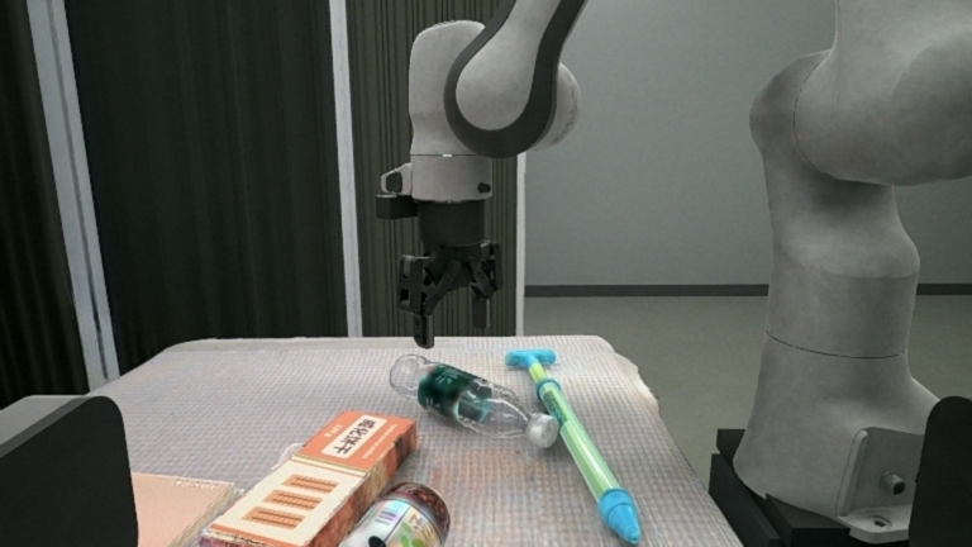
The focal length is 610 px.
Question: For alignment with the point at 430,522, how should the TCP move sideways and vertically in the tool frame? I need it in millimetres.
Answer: left 45 mm, down 243 mm

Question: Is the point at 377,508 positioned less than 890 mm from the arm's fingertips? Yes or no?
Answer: yes

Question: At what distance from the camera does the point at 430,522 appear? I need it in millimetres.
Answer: 451 mm

